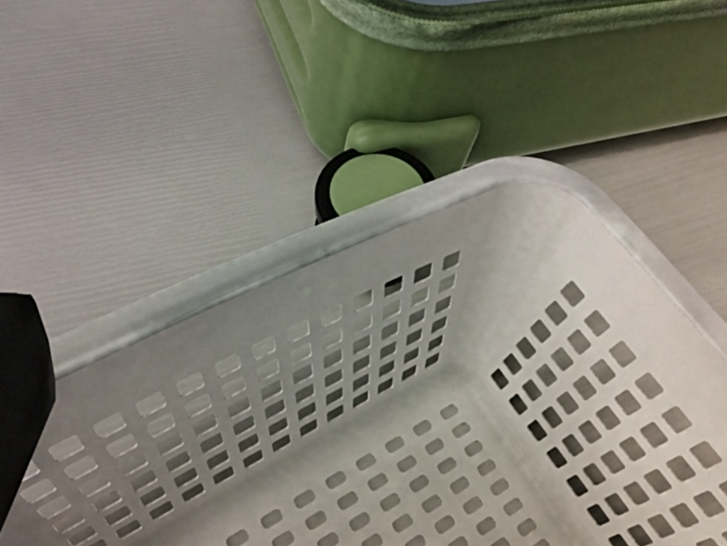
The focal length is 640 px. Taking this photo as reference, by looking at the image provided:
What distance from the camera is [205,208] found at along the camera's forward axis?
337mm

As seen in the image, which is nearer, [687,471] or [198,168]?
[687,471]

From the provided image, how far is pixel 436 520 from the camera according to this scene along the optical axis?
0.27 metres

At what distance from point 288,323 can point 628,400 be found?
7.57 inches

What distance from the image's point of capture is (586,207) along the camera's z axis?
0.23 meters

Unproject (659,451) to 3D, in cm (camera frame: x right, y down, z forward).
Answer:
(10.9, 6.6, 23.6)

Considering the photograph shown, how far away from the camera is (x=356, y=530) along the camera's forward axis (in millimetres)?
268

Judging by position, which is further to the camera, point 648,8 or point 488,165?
point 648,8

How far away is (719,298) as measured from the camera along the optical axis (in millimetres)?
358

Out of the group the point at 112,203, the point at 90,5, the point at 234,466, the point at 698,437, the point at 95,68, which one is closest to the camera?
the point at 698,437

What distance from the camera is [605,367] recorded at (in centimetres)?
32.5

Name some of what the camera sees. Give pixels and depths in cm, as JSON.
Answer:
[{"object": "white plastic basket", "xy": [228, 306], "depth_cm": 19.5}]

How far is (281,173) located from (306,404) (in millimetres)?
149

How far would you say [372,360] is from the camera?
0.860ft

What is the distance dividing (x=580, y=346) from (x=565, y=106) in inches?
4.90

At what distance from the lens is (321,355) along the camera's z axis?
0.784 ft

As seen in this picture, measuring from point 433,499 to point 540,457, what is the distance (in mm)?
51

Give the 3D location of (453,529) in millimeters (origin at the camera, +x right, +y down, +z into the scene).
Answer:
(38, 109, 273)
